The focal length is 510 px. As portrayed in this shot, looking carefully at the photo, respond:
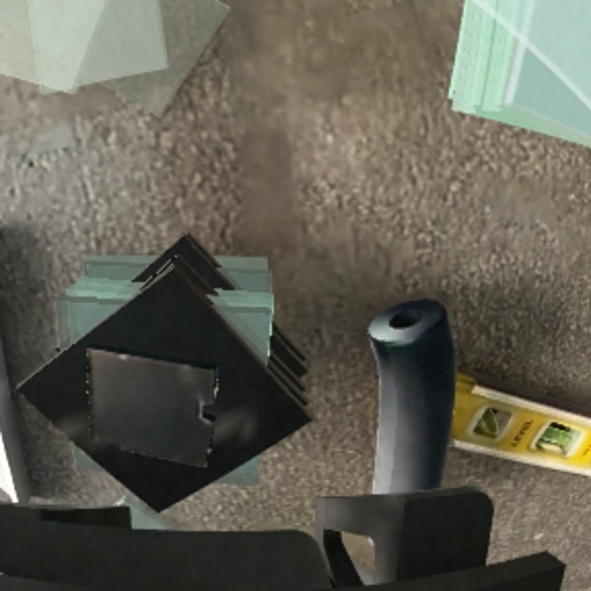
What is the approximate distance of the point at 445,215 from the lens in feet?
0.817

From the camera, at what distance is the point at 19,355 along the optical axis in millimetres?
262

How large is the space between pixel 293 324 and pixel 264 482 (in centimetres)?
11.1

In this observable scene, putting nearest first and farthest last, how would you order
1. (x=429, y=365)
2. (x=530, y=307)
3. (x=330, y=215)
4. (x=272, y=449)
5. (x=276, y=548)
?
1. (x=276, y=548)
2. (x=429, y=365)
3. (x=330, y=215)
4. (x=530, y=307)
5. (x=272, y=449)

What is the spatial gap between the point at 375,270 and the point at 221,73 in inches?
4.86

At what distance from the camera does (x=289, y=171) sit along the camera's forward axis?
0.775ft

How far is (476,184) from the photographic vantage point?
244 millimetres

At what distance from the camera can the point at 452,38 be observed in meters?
0.217

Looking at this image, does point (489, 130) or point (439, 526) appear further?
point (489, 130)

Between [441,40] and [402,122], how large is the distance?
0.046 metres

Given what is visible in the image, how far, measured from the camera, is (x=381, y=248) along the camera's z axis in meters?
0.253

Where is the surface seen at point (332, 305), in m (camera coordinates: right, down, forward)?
(0.019, 0.005, 0.263)

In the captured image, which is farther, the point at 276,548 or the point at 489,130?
the point at 489,130

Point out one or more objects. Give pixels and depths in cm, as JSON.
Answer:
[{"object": "black curved cylinder", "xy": [423, 392], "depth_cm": 22.4}, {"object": "dark square", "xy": [141, 326], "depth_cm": 19.4}, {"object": "yellow spirit level", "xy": [548, 447], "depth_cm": 29.8}]

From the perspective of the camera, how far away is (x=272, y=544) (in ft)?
0.258

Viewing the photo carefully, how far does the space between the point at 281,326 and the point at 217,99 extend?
0.119 m

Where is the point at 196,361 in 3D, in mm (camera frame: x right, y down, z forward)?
(-39, 27, 200)

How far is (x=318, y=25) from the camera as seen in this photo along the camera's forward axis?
0.695ft
